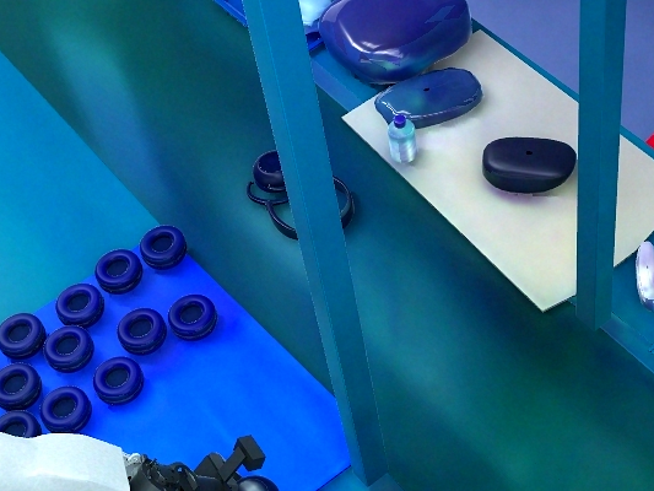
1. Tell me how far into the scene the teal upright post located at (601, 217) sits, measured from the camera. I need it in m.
Approx. 1.89 metres
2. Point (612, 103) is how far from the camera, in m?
Approx. 1.72 metres
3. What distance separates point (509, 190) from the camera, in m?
Approx. 2.28 metres
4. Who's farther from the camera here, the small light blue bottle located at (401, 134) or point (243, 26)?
Point (243, 26)
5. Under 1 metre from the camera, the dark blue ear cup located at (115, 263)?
Nope
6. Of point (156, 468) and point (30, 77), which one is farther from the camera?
Point (30, 77)
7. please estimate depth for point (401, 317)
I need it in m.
Approx. 2.18 metres
